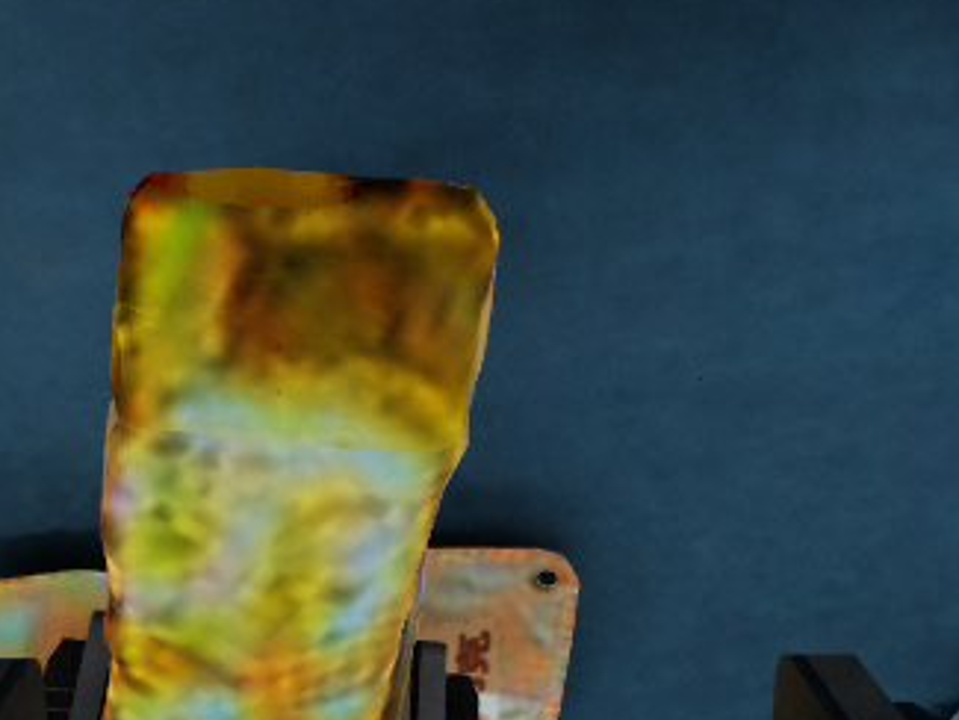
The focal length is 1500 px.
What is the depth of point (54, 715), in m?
0.275
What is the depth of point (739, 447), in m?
0.393
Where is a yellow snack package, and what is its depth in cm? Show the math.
Position in the image: (290, 712)
Endpoints: (106, 558), (424, 586)
Span in pixels = sqrt((424 - 106)**2 + (586 - 558)**2) = 319 px
Physical span ~ 5.1 cm
Depth = focal length * physical span / span in pixels = 1500 * 5.1 / 319 = 24.0 cm
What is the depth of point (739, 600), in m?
0.426
